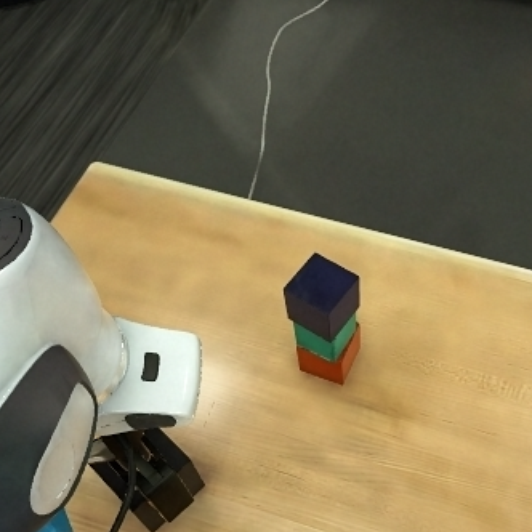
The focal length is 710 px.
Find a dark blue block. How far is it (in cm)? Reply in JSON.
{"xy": [321, 290], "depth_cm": 62.7}
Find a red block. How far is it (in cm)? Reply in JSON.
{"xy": [334, 375], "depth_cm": 73.0}
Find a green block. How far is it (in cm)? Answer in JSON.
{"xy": [335, 345], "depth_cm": 67.0}
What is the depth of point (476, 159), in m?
2.276
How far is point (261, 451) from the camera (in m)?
0.707
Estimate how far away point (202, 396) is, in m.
0.738
